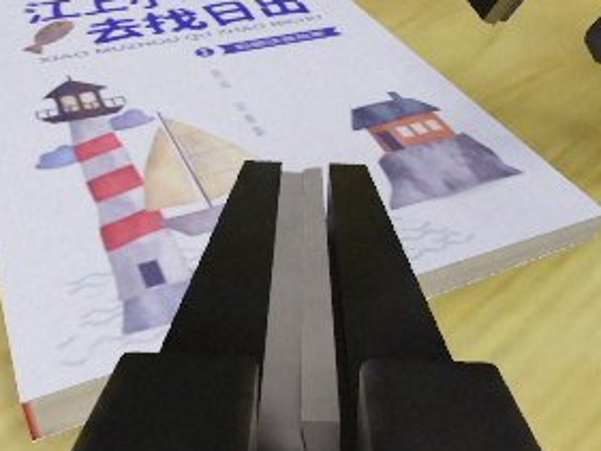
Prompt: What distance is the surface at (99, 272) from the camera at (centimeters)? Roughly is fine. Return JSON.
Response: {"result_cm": 16}

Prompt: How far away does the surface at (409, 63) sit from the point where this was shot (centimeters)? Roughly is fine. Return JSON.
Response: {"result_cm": 24}

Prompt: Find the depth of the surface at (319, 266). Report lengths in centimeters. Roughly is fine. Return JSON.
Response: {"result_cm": 5}

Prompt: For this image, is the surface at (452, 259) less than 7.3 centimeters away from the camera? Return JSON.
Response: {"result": false}

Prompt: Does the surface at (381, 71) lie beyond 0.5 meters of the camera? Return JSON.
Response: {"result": false}

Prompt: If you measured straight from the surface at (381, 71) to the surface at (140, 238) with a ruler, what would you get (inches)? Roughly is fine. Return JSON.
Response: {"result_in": 4}

